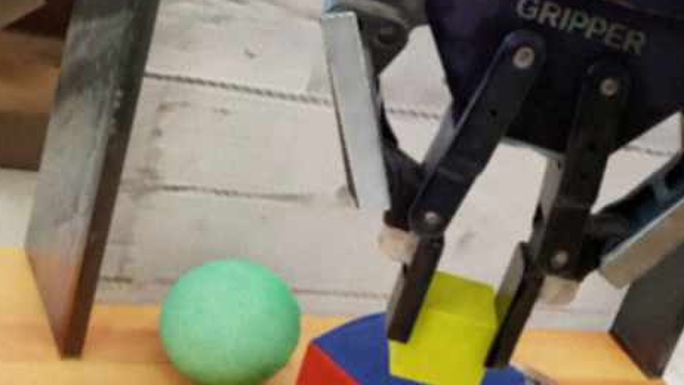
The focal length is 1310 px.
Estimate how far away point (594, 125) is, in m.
0.366
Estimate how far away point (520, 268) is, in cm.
40.3
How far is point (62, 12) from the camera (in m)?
2.176
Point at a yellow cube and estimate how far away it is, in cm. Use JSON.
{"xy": [456, 360], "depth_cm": 41.6}
